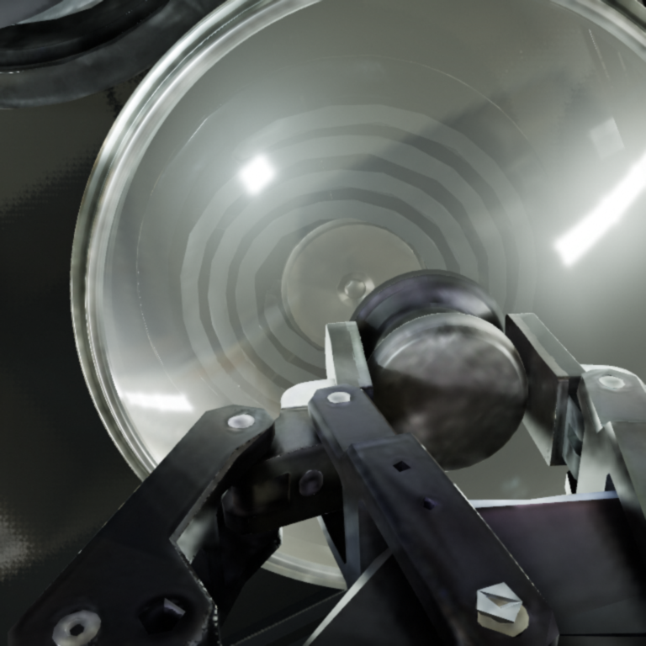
Input: For this image, determine the depth of point <359, 542>. I need it in cm.
Output: 10.2
Input: For this image, determine the depth of point <543, 524>. I need it in cm.
Output: 9.4
Input: For this image, determine the depth of point <500, 400>. I need it in cm.
Output: 15.0
Input: For this image, determine the depth of point <588, 574>. I need it in cm.
Output: 8.4
Input: For this image, determine the depth of point <325, 579>. I need it in cm.
Output: 22.5
